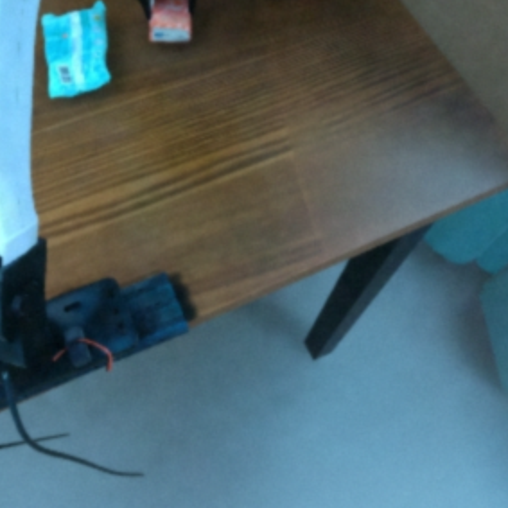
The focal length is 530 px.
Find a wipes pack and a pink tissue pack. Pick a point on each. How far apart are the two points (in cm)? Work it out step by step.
Wipes pack: at (67, 51), depth ≈ 63.4 cm
Pink tissue pack: at (167, 8), depth ≈ 64.4 cm
Difference across the image ≈ 13.1 cm
Depth difference = 64.4 - 63.4 = 1.0 cm
Distance = √(difference across the image² + depth difference²) = √(13.1² + 1.0²) = 13.1 cm
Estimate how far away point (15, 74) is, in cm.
31.2
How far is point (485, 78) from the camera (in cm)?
59.5
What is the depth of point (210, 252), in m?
0.547
